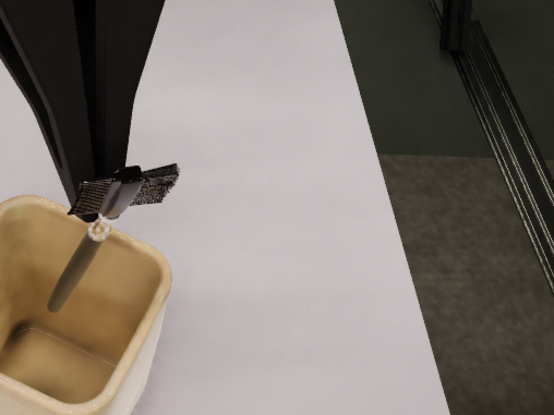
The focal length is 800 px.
Which is farther away in this picture, the surface at (x=218, y=80) or the eyebrow comb brush at (x=122, y=191)?
A. the surface at (x=218, y=80) B. the eyebrow comb brush at (x=122, y=191)
A
How far back from the lens is the surface at (x=392, y=95)?
A. 323.2 centimetres B. 79.0 centimetres C. 653.6 centimetres D. 159.8 centimetres
D
From the camera, how far is the surface at (x=545, y=214)?
A. 38.9 centimetres B. 75.6 centimetres C. 147.1 centimetres D. 20.0 centimetres
C
please estimate depth for the surface at (x=275, y=303)
A. 30.0 centimetres B. 45.1 centimetres
B
